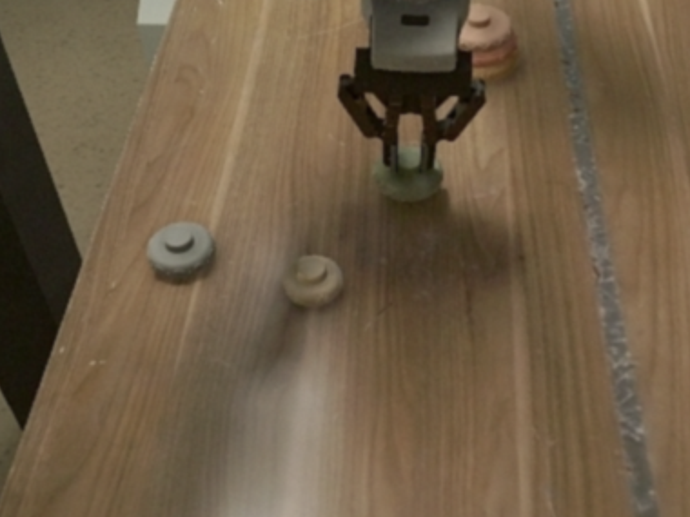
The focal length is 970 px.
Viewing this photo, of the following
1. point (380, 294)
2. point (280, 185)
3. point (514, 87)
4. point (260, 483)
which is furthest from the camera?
point (514, 87)

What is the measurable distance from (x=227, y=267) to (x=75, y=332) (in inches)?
5.64

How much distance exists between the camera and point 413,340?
825mm

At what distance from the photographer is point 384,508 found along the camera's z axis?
72.5 cm

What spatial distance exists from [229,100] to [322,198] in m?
0.184

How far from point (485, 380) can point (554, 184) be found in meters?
0.243

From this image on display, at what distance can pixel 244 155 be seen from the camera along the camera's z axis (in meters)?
0.989

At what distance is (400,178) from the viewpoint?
2.972ft

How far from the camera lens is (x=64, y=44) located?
102.19 inches

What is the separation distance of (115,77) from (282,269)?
1758 millimetres

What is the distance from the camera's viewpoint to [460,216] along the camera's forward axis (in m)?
0.918

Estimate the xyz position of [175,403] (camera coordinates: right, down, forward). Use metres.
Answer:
(-0.137, 0.117, 0.795)

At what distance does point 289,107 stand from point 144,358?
1.114 ft

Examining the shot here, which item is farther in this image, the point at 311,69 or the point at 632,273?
the point at 311,69

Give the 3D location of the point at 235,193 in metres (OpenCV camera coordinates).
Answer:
(-0.107, -0.064, 0.953)

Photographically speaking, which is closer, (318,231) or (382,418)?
(382,418)

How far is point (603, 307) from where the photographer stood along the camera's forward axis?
839 mm

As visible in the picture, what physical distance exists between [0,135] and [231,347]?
0.595 metres

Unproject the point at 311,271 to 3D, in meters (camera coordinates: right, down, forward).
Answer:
(-0.029, 0.011, 0.846)

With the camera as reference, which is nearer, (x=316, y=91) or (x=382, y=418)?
(x=382, y=418)

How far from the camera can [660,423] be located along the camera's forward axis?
0.761 meters

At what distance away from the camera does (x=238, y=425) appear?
778 mm

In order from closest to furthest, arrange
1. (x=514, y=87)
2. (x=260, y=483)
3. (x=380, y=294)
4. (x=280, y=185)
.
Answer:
1. (x=260, y=483)
2. (x=380, y=294)
3. (x=280, y=185)
4. (x=514, y=87)
